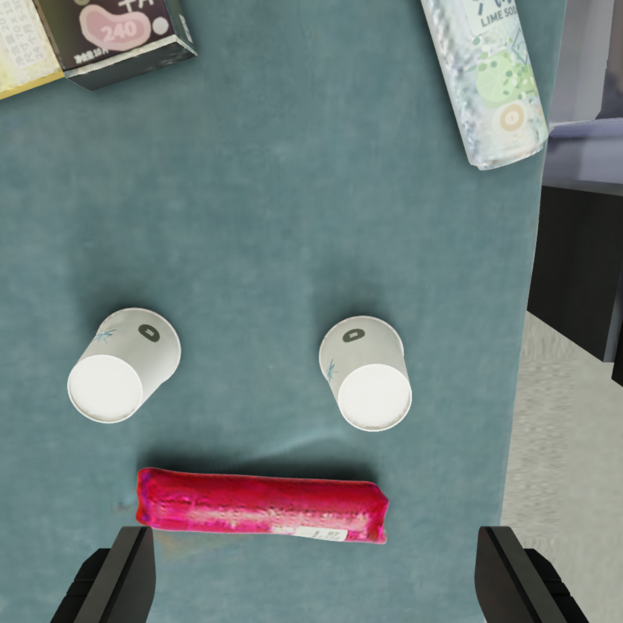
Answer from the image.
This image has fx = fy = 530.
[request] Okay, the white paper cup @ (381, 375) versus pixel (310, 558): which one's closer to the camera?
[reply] The white paper cup @ (381, 375)
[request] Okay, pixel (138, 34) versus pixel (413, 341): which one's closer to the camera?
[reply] Pixel (138, 34)
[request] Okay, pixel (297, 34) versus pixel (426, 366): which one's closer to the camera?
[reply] Pixel (297, 34)
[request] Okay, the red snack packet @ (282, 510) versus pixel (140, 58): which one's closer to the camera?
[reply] Pixel (140, 58)
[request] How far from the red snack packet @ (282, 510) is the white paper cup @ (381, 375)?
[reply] 6.2 inches
